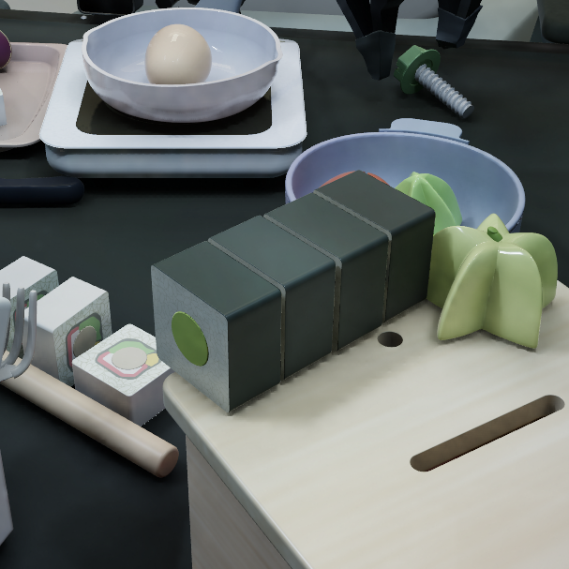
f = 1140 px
Query: Checking: how far is the frying pan at pixel (115, 82) from my camera right now?
Result: ~25.1 inches
Query: From where the camera stands, is the green screw at pixel (418, 60) or point (368, 416) closer?
Result: Point (368, 416)
Query: The green screw at pixel (418, 60) and the frying pan at pixel (115, 82): distance?
Result: ~8.7 inches
Query: Taking 6 inches as the threshold, is point (175, 398) beyond it from the camera? Return a boolean.
Result: True
